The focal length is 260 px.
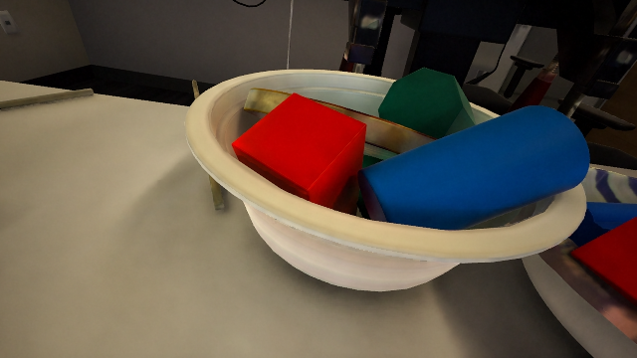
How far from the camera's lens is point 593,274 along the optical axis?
82 mm

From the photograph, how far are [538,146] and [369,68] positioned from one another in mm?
1092

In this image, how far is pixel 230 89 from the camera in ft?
0.410

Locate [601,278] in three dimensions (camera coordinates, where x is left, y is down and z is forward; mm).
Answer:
(-87, 31, 80)

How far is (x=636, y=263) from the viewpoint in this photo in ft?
0.252

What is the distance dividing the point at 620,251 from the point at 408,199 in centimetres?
7.1

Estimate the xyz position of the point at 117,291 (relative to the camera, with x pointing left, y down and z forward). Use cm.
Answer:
(7.6, 4.3, 10.0)

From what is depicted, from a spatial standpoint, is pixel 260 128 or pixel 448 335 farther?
pixel 448 335

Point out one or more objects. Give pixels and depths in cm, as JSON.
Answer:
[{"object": "thin stick", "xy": [91, 91], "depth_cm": 24.0}, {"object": "blue block", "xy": [487, 169], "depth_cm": 7.2}, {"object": "wooden stick", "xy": [216, 197], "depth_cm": 14.2}]

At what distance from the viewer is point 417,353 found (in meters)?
0.095

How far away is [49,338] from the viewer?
8.5cm

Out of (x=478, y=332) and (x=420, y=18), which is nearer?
(x=478, y=332)

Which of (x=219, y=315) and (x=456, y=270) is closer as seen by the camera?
(x=219, y=315)

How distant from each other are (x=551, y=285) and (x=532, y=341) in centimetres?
2.4

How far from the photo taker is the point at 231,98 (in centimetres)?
12.7

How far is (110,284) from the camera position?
10.2cm

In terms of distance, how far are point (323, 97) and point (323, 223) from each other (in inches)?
5.21

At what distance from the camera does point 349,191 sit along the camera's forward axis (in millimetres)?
96
